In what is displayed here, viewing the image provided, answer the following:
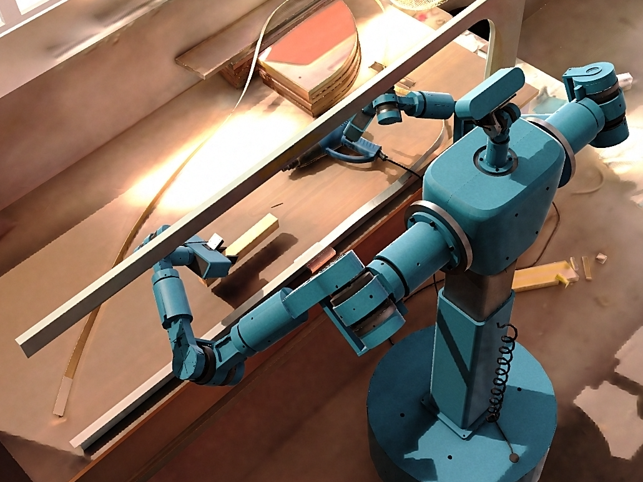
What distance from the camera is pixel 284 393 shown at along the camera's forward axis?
297.0cm

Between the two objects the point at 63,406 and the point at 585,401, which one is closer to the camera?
the point at 63,406

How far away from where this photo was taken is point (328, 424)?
2888 mm

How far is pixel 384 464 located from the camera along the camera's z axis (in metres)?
2.571

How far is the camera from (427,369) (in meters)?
2.663

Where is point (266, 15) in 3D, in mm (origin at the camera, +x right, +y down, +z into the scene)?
(-171, -705, 2735)

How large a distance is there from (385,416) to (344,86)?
39.23 inches

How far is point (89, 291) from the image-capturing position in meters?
1.693

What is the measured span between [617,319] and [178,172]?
1.629m

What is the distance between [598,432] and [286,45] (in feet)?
5.180

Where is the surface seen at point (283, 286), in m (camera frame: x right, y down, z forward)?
(-0.098, 0.116, 2.237)

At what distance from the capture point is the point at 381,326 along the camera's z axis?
1.667 meters

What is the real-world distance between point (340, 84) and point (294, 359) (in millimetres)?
988

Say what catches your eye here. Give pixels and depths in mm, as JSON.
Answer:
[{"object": "light brown wooden block", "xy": [271, 222], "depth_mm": 2290}, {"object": "long narrow board", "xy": [213, 55], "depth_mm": 2626}, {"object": "edge banding strip", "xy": [63, 389], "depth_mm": 2083}, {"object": "rounded shelf board", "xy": [314, 61], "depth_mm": 2615}]

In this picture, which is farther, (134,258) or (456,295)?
(456,295)

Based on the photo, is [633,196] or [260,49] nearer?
[260,49]

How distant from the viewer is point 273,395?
296.6 cm

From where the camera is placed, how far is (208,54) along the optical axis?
2.631 meters
